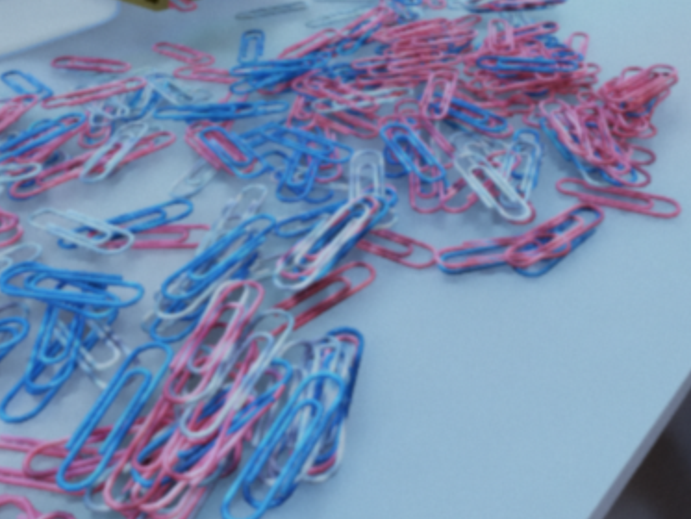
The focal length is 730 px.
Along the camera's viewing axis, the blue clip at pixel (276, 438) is 12 centimeters out.
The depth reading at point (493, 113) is 20 centimeters.
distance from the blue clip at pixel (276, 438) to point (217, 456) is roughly 1 centimeter
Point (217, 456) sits 12 centimeters from the camera.
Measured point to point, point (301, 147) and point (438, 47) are 8 centimeters apart.
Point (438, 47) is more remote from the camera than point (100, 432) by 11 centimeters.
